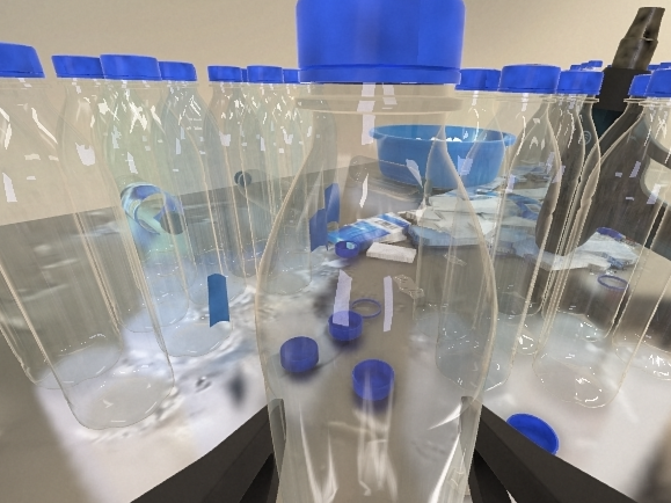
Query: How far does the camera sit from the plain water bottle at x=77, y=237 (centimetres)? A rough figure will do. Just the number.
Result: 18
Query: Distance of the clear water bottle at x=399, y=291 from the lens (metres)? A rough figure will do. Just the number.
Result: 0.06
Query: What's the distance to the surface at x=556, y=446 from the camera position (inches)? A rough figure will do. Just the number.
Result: 7
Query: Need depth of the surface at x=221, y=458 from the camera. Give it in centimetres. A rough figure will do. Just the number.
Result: 7
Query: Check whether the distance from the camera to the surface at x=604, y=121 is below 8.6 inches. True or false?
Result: False.
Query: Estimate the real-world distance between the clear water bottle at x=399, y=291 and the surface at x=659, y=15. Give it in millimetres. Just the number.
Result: 468
